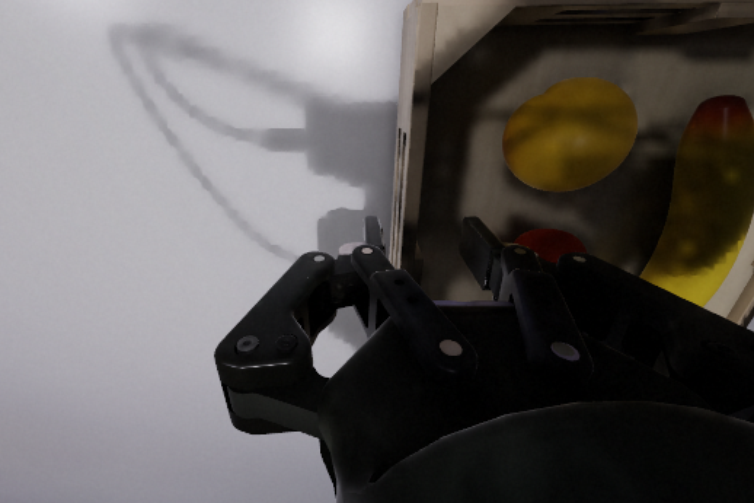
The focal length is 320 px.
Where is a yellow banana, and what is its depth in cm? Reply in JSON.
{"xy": [703, 238], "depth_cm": 19.5}
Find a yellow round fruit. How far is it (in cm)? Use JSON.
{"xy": [594, 118], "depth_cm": 15.2}
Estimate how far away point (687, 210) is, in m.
0.198
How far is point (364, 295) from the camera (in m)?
0.126
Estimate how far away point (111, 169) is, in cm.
22.9
